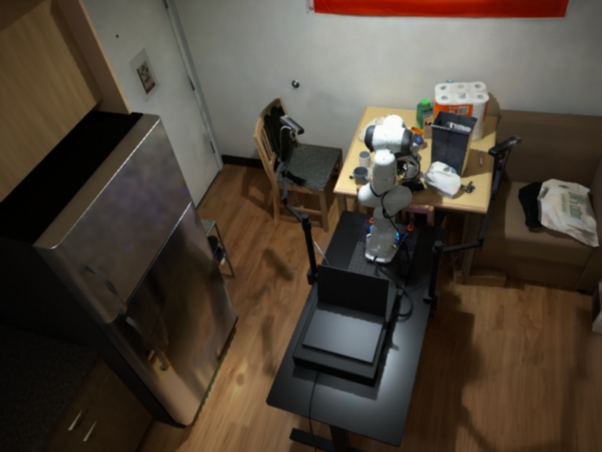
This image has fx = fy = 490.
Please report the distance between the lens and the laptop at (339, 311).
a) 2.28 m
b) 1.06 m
a)

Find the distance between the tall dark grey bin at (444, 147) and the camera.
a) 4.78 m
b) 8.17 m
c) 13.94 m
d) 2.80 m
d)

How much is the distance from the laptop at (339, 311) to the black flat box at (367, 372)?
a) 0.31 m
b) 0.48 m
a)

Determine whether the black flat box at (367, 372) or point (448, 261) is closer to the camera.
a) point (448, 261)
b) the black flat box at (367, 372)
b)

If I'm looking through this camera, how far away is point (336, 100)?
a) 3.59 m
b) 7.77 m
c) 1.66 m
a)

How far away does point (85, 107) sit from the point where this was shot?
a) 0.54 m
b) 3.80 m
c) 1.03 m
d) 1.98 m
d)

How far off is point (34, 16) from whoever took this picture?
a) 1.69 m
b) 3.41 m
a)

